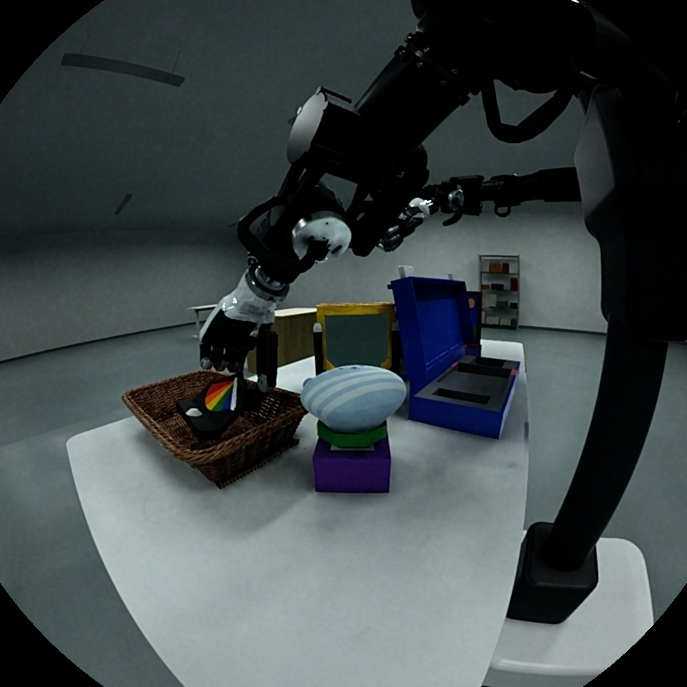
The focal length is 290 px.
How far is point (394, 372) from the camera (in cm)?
46.3
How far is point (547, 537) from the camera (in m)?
0.427
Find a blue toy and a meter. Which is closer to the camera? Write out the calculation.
Blue toy: at (362, 399), depth ≈ 24.5 cm
Meter: at (209, 406), depth ≈ 33.2 cm
Depths: 24.5 < 33.2
Closer to the camera: blue toy
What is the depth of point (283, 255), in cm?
28.9
